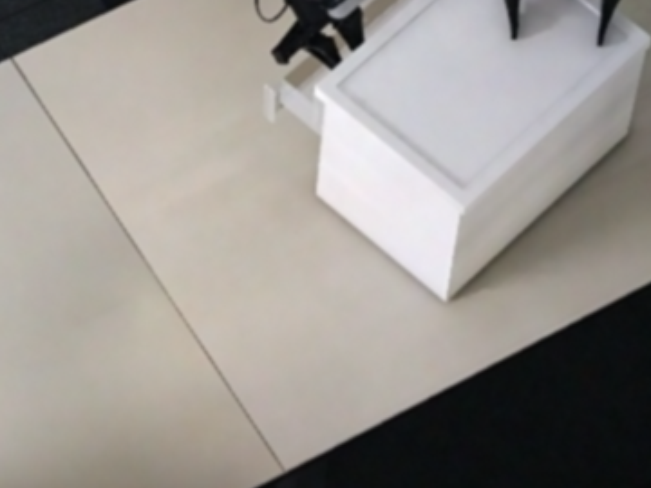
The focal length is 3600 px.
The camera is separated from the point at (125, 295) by 4.51 meters.
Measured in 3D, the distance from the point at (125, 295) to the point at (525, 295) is 0.50 meters.
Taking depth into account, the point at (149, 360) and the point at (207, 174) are 0.28 meters apart.
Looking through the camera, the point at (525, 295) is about 4.54 meters away.
